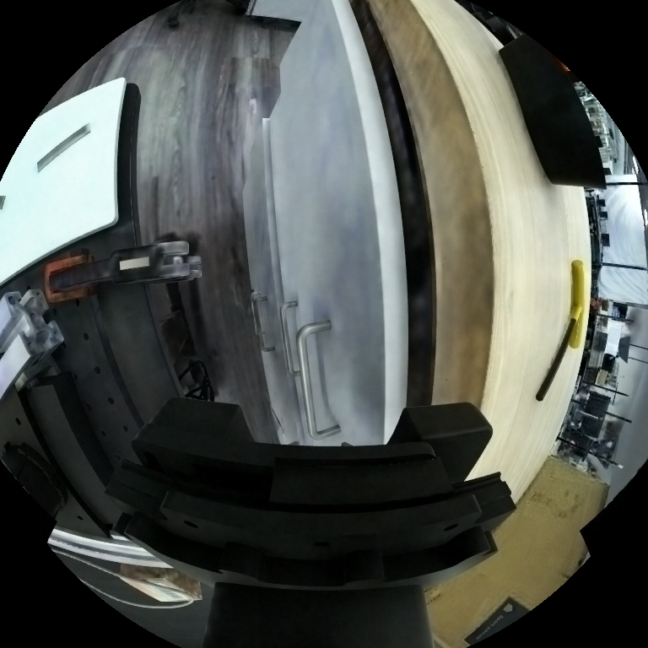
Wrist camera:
### I need to know which is nearer the camera, point x=462, y=239 or the drawer near x=341, y=156.
(A) the drawer near x=341, y=156 (B) point x=462, y=239
B

### which is deeper the black bin near x=553, y=173 or point x=296, y=146
(A) point x=296, y=146 (B) the black bin near x=553, y=173
A

### Measure how far point x=462, y=239 and point x=311, y=363 are from each other.
(A) 19.3 centimeters (B) 41.9 centimeters (C) 8.9 centimeters
A

### So how far away from us is point x=368, y=340 in this picture?
(A) 7.6 centimeters (B) 53.6 centimeters (C) 27.9 centimeters (D) 14.6 centimeters
D

### Please tell me the depth of point x=72, y=406 as seen from the camera.
(A) 10.0 centimeters (B) 20.0 centimeters (C) 2.5 centimeters (D) 5.0 centimeters
A

